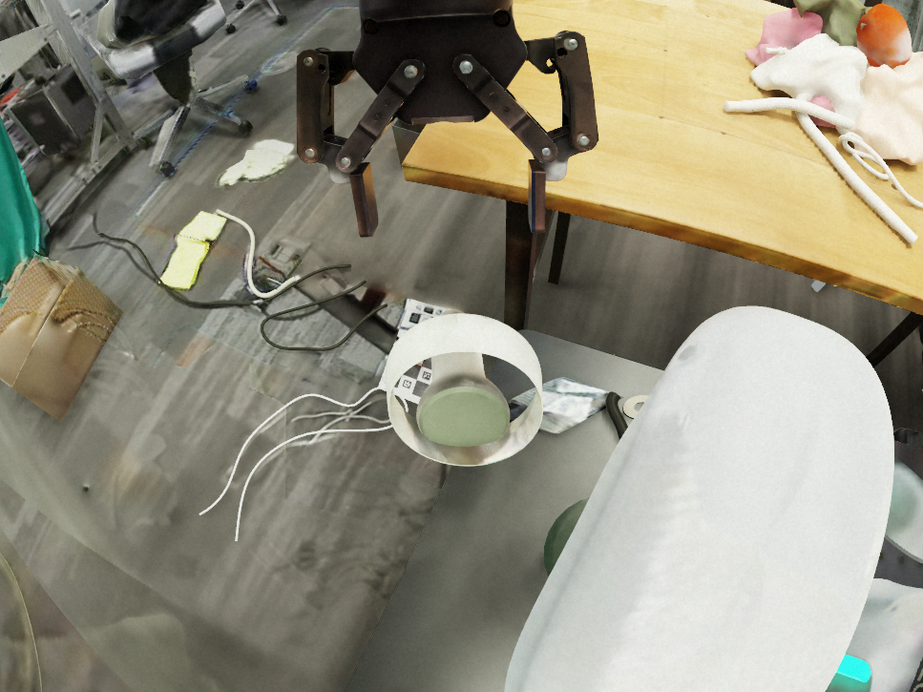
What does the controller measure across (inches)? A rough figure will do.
3
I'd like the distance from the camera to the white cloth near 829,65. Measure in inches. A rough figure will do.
15
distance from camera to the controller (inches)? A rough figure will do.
10
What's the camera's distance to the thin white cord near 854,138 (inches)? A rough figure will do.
14
